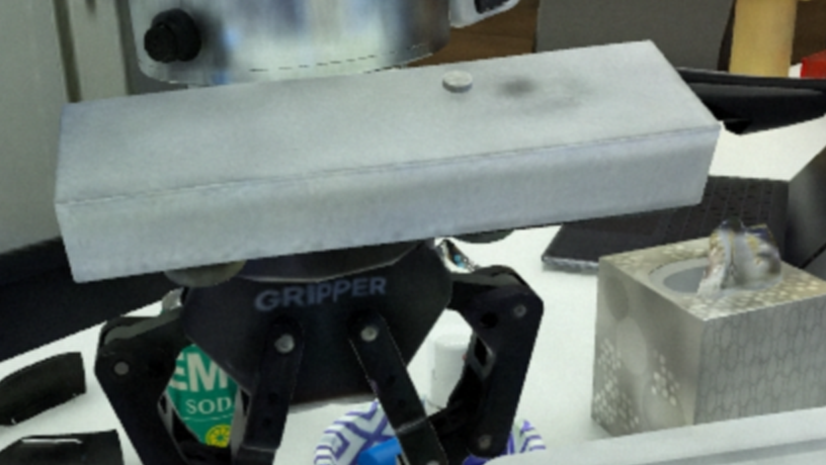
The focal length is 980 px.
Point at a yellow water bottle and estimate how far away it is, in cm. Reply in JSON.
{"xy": [763, 50], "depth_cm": 154.4}
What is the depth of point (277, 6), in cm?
23.3
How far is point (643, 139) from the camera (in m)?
0.196
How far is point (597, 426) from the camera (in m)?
0.729
